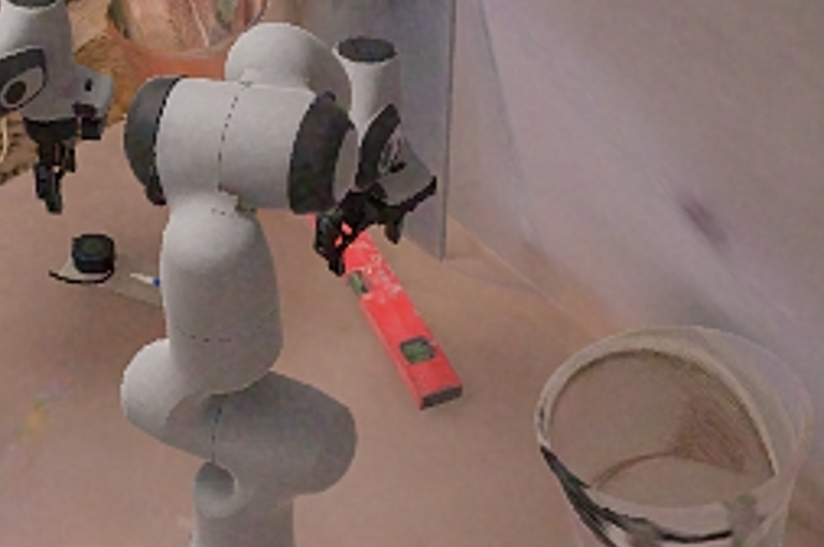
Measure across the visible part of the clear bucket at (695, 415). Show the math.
Physical span ≈ 27.5 cm
Opposite edges: (537, 429), (788, 501)
Span in pixels = √((788 - 537)² + (501 - 429)²) = 261 px
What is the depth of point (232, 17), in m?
2.490
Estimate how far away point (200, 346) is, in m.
1.546
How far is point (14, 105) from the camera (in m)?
2.064
